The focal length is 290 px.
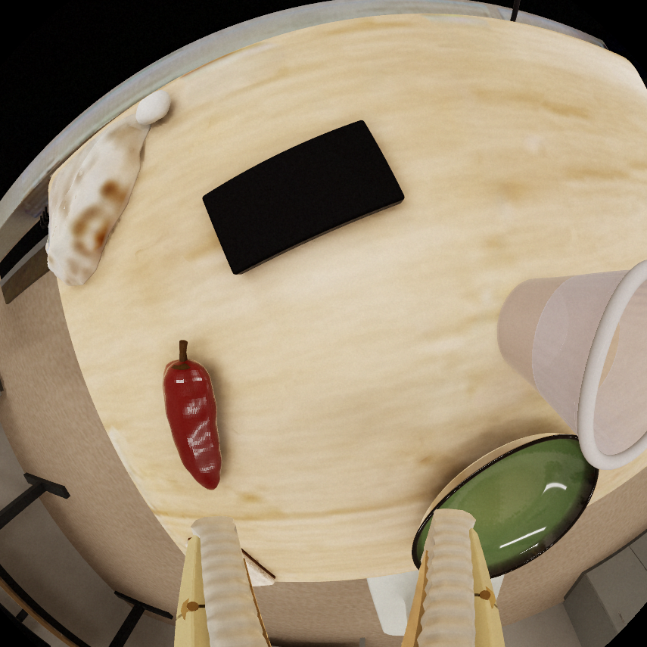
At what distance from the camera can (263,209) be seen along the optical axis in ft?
0.59

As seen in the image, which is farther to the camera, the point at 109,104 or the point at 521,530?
the point at 109,104

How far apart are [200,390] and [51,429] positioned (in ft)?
4.66

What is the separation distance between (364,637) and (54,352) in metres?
2.14

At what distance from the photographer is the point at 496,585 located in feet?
1.40

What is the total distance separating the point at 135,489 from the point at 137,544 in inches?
20.04

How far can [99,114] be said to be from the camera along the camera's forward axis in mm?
458

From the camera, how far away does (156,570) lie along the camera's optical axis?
3.200 ft

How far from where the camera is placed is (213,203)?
18.1 centimetres

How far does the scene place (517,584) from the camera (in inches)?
30.53

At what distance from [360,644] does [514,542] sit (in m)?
1.71

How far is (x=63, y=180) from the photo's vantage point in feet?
0.63

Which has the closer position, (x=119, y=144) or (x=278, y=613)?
(x=119, y=144)

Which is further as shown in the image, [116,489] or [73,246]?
[116,489]

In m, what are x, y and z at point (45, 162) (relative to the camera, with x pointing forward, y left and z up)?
(0.493, 0.847, 0.513)

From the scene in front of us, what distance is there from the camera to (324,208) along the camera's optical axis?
0.575 ft

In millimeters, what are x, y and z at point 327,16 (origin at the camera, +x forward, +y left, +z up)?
(379, -11, 678)
